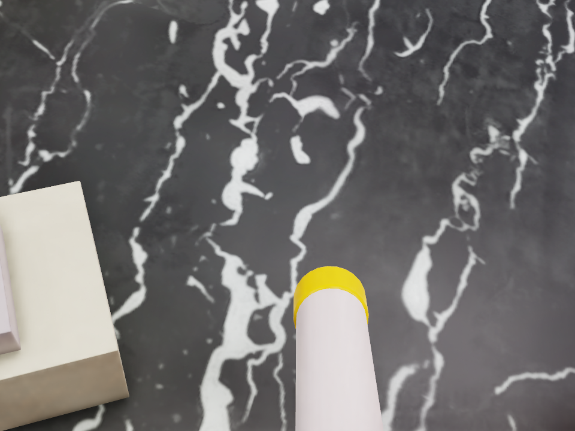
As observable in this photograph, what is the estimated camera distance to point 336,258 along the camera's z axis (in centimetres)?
28.4

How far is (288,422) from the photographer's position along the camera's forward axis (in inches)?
10.11

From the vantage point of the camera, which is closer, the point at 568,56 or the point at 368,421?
the point at 368,421

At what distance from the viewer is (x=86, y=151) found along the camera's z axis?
0.29 meters

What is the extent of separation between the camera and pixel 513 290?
11.22 inches

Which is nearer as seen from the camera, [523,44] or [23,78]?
[23,78]

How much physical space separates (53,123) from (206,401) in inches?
4.48

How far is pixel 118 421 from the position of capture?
0.25 metres

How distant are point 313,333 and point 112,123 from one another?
0.604ft

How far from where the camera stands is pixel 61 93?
304mm

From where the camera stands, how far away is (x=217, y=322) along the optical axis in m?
0.27

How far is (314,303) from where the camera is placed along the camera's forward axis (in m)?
0.15

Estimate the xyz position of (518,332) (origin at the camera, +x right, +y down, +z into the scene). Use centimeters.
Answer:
(7.6, 3.9, 27.8)

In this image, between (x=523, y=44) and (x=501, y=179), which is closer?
(x=501, y=179)

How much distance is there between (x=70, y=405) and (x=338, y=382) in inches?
5.75

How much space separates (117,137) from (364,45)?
0.336ft

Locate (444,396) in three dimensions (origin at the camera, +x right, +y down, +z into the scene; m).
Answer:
(0.049, 0.057, 0.265)

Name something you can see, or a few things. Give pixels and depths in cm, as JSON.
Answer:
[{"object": "white glue stick", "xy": [338, 397], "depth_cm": 11.8}]
